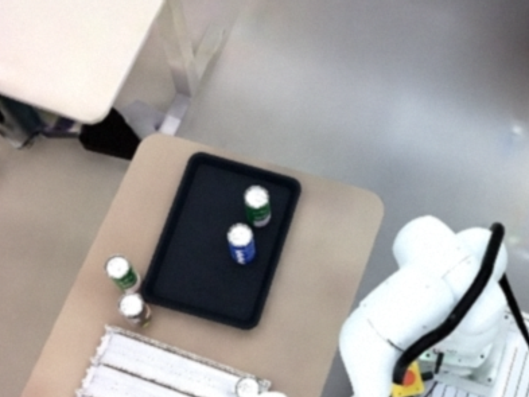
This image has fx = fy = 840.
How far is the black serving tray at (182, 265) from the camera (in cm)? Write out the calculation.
Actual size ≈ 37.7 cm
Edge pixels: (196, 316), (245, 164)
Size in the image = √((245 - 196)² + (316 - 164)²) = 160 px
Depth = focal length × actual size / size in the image = 840 × 37.7 / 160 = 197.9 cm
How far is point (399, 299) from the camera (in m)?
1.304
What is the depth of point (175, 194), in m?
1.969
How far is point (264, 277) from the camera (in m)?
1.922
